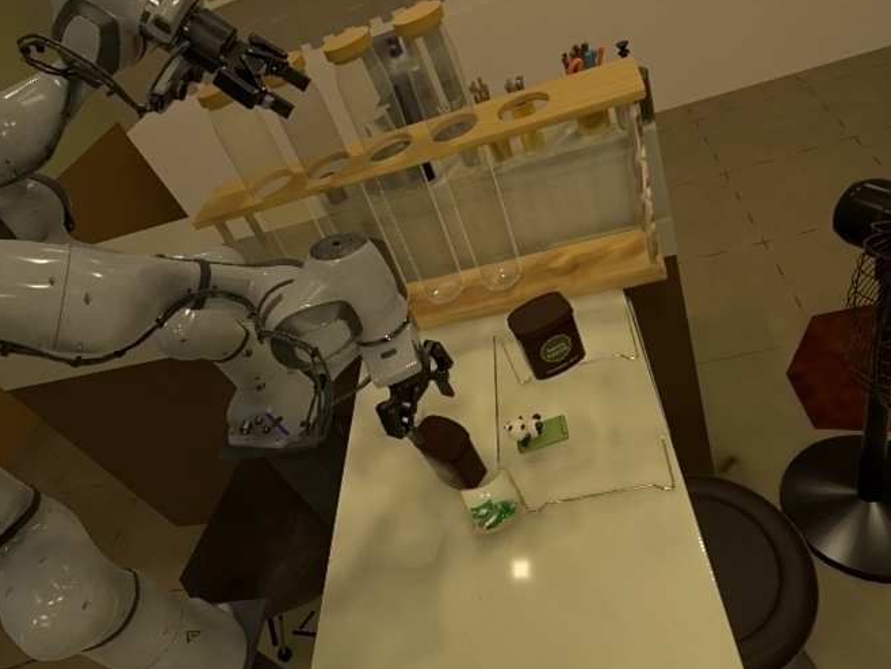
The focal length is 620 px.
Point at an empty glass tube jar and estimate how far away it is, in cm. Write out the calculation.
Position in the image: (480, 207)
Edges: (461, 227), (504, 212)
Apparent size = sqrt((504 - 461)^2 + (227 - 212)^2) = 46 px
True size ≈ 9.2 cm
Depth = focal length * true size / apparent size = 620 * 9.2 / 46 = 124.0 cm
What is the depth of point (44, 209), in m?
1.053
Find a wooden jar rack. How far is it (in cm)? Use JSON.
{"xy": [576, 94], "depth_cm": 109.1}
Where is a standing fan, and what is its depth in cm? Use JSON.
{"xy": [879, 532], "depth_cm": 168.6}
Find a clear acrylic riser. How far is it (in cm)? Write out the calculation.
Position in the image: (601, 385)
Edges: (497, 428), (658, 391)
Apparent size = sqrt((658 - 497)^2 + (428 - 391)^2) = 165 px
True size ≈ 24.5 cm
Depth = focal length * true size / apparent size = 620 * 24.5 / 165 = 92.1 cm
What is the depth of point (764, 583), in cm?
111.9
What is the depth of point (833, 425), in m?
1.992
